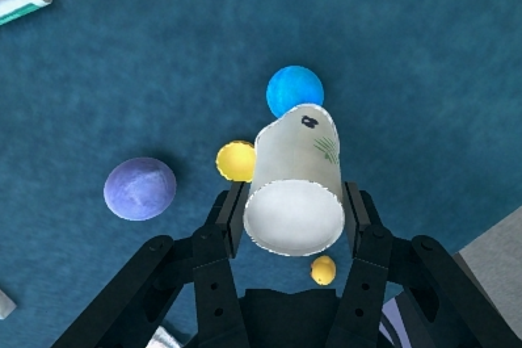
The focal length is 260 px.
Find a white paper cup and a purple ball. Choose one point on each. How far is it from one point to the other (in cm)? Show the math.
White paper cup: pixel (277, 214), depth ≈ 14.0 cm
Purple ball: pixel (154, 180), depth ≈ 24.9 cm
Difference in the image plane ≈ 12.5 cm
Depth difference = 24.9 − 14.0 = 10.9 cm
Straight-line distance = √(difference in the image plane² + depth difference²) = √(12.5² + 10.9²) = 16.6 cm
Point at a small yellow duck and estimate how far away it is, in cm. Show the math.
Position in the image: (323, 272)
Edge pixels: (314, 279), (332, 260)
Span in the image = √((332 − 314)² + (279 − 260)²) = 26 px
True span ≈ 3.3 cm
Depth = focal length × true span ÷ span in the image = 260 × 3.3 ÷ 26 = 33.0 cm
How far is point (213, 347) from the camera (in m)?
0.067
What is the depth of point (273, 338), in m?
0.076
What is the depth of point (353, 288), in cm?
8.4
